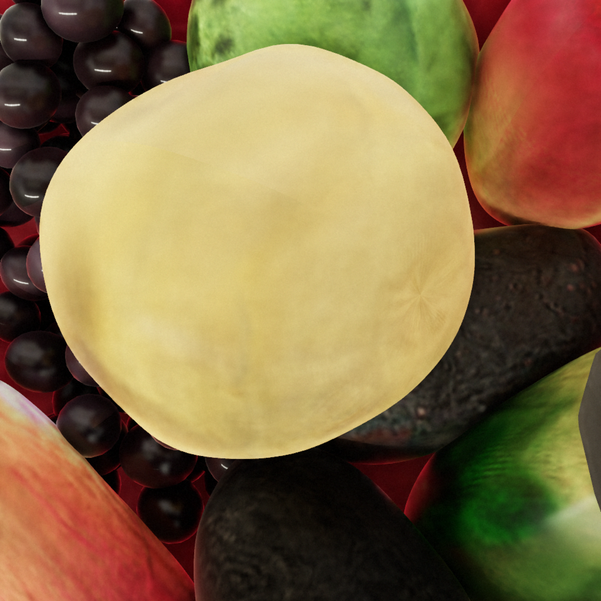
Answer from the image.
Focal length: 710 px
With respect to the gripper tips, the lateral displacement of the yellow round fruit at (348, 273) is 9 mm to the right.
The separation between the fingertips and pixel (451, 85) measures 87 mm.
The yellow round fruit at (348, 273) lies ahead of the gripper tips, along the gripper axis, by 5 mm.
